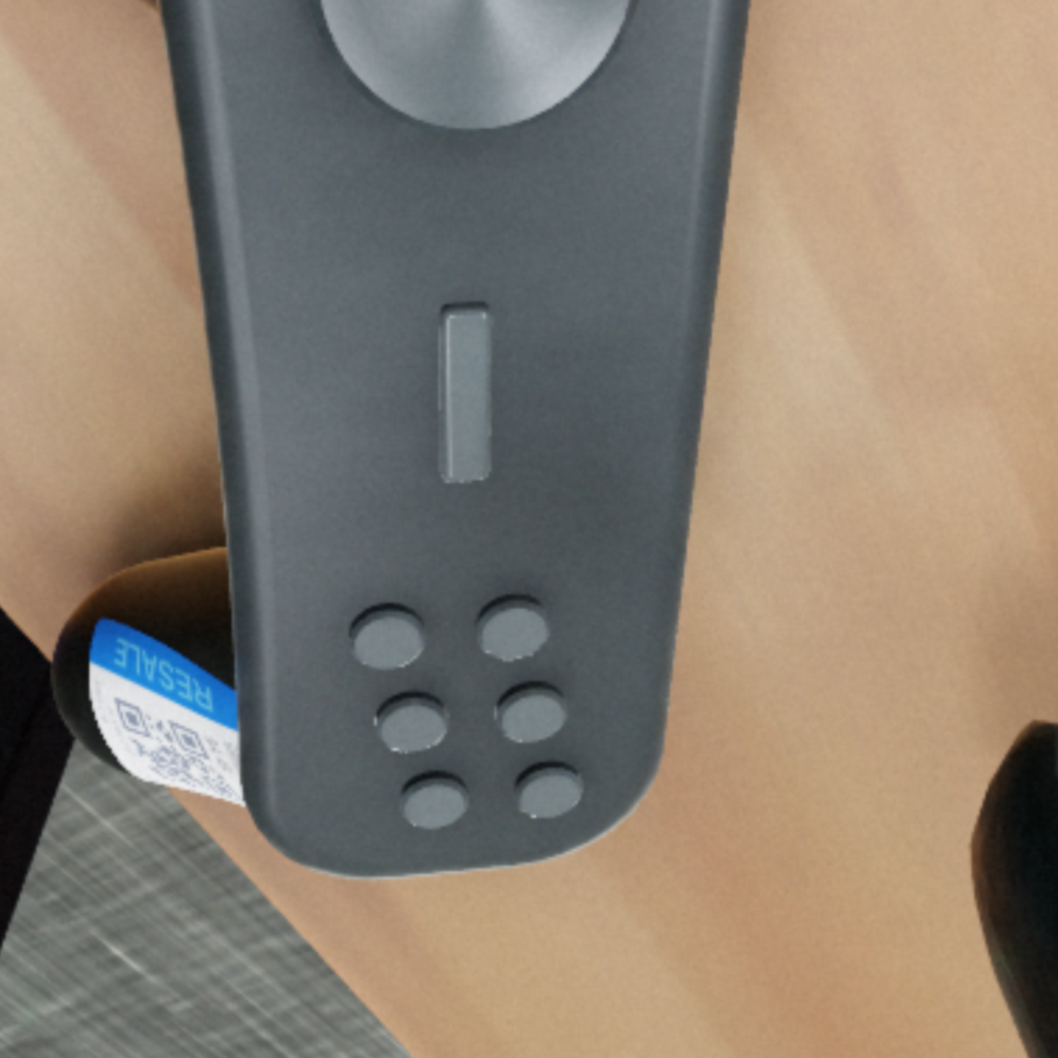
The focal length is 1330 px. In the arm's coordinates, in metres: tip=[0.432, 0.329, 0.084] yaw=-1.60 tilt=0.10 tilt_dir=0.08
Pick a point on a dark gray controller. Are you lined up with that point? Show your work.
Dark gray controller: at (475, 180)
Spot straight below the gripper: (429, 492)
Gap right in the picture ≈ 0.005 m
Gap up in the picture ≈ 0.034 m
Picture right, in the arm's axes = (cos(yaw), sin(yaw)) = (cos(-1.60), sin(-1.60)) = (-0.029, -1.000)
Picture up, in the arm's axes = (-sin(yaw), cos(yaw)) = (1.000, -0.029)
Move = gap right * picture right + gap up * picture up = 0.005 * (-0.029, -1.000) + 0.034 * (1.000, -0.029) = (0.034, -0.006) m
Goal = tip + move = (0.432, 0.329) + (0.034, -0.006) = (0.466, 0.323) m
Distance to move = sqrt(0.034^2 + (-0.006)^2) = 0.035 m
Lined up (within 0.02 m)? 0.035 >= 0.02, so no
